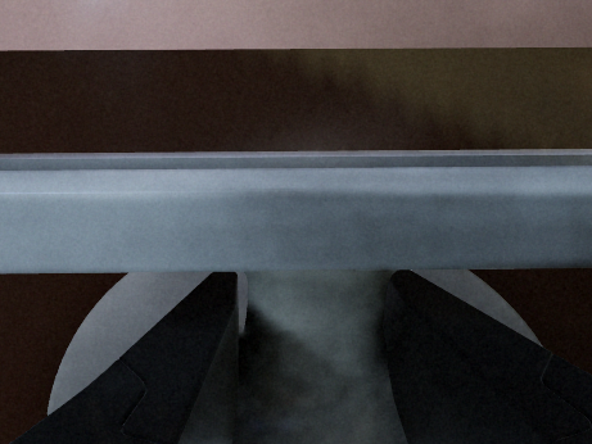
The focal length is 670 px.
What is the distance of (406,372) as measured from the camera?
9.6cm

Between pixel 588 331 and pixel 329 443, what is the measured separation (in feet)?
0.27

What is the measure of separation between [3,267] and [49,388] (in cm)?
6.0

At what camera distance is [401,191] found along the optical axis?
0.267 feet

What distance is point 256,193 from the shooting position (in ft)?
0.26

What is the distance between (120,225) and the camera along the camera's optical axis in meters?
0.08

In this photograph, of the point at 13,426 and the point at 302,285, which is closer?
the point at 302,285

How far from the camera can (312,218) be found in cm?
8.3

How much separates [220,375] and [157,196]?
0.02m

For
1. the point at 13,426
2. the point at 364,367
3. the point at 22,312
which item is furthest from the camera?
the point at 22,312

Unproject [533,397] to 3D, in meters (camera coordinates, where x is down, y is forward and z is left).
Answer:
(0.018, 0.068, -0.024)

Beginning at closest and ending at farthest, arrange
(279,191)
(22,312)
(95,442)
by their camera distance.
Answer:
1. (95,442)
2. (279,191)
3. (22,312)

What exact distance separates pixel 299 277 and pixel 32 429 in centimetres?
4.1

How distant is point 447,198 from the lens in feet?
0.27

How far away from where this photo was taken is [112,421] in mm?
62

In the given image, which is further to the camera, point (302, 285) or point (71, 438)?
point (302, 285)

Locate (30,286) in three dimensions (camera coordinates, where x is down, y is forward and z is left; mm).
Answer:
(15, 155, 63)

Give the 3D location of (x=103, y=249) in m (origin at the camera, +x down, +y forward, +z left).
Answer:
(0.004, 0.084, 0.025)

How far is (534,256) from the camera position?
8.9cm

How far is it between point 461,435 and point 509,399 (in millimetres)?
13

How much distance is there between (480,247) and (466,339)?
0.01 meters

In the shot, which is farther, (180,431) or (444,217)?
(444,217)

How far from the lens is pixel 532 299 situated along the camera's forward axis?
0.16m
